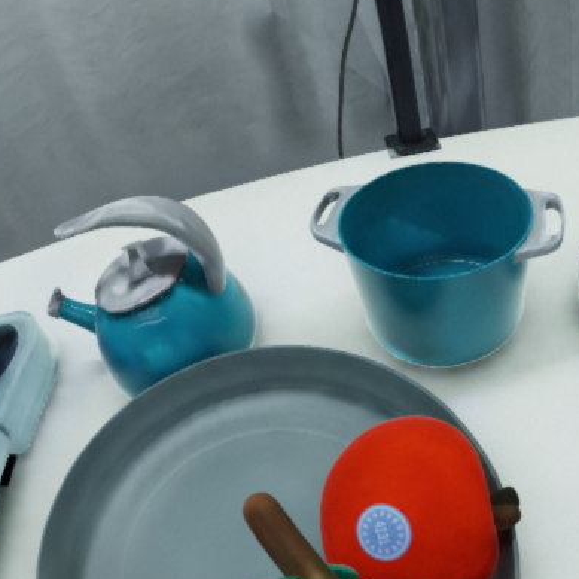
Q1. How far are the teal pot @ (417,292) and the teal kettle @ (168,334) from each other? Use cm. Roughly is fine. Just the number.
A1. 15

Q2. Does the red fruit plushie @ (411,532) appear deeper in the image than the spot at (157,106)?
A2. Nope

Q3. What's the distance from my viewpoint to the teal pot @ (417,292)? Use cm. Roughly is fine. Just the number.
A3. 23

Q4. How much more distant from the viewpoint is the spot at (219,487) than the spot at (451,535)? Use cm. Roughly is fine. Just the number.
A4. 12

Q5. Check whether the distance from the camera to the teal kettle @ (168,334) is below 60 centimetres.
A5. Yep

Q6. Between the spot at (532,210) and the spot at (15,72), which is further from where the shot was taken?
A6. spot at (15,72)

Q7. From the camera's point of view, is the spot at (6,325) more than 90 centimetres away?
A7. Nope

Q8. Give the depth of the spot at (398,328) relative to the camera. Use cm. Roughly is fine. Just the number.
A8. 26

